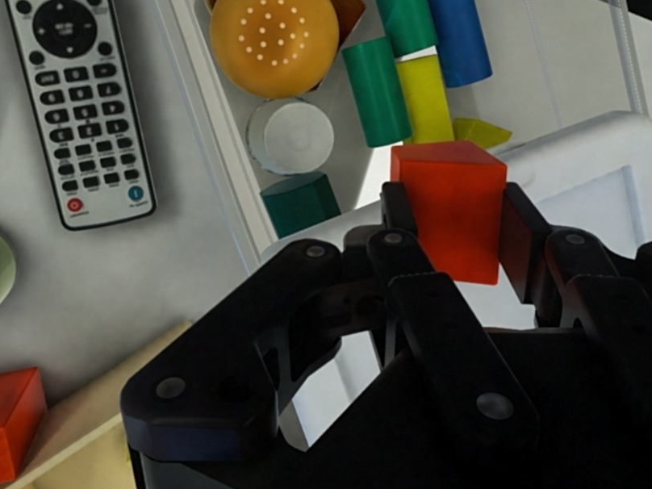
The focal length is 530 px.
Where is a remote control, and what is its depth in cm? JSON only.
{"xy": [89, 188], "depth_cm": 28.5}
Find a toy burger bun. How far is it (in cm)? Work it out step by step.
Pixel: (287, 9)
Endpoints: (209, 32), (338, 32)
Span in the image = 338 − 209 = 129 px
Actual span ≈ 7.1 cm
Distance = focal length × actual span ÷ span in the image = 530 × 7.1 ÷ 129 = 29.2 cm
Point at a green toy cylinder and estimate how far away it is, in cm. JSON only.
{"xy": [404, 31], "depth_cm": 30.8}
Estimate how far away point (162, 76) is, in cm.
30.6
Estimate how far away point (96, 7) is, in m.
0.273
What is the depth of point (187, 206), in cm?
32.0
